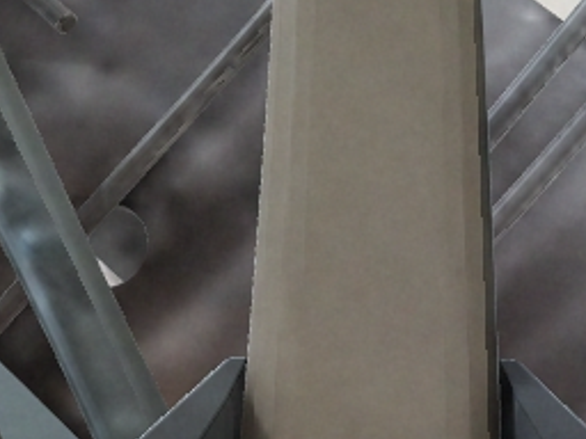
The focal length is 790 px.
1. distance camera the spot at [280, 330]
4.1 inches
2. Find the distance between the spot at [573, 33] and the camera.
6.5 inches
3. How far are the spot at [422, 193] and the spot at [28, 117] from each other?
4.1 inches
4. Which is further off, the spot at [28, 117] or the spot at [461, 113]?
The spot at [28, 117]
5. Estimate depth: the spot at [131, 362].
6.3 inches
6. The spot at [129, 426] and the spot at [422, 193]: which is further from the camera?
The spot at [129, 426]
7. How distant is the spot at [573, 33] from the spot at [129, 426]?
4.8 inches
